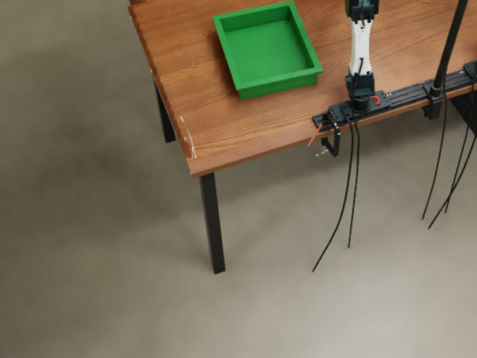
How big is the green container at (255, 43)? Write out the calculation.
Actual span: about 29.5 cm
Opposite edges: (225, 58), (309, 40)
Apparent span = sqrt((309 - 225)^2 + (58 - 40)^2) = 86 px
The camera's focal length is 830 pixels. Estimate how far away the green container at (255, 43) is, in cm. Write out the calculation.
Depth = focal length * actual span / apparent span = 830 * 29.5 / 86 = 284.7 cm
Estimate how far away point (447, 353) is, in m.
2.943
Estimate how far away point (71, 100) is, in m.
3.741
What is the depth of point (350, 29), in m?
2.973
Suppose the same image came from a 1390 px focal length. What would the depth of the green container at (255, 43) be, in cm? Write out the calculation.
Depth = focal length * actual span / apparent span = 1390 * 29.5 / 86 = 476.8 cm
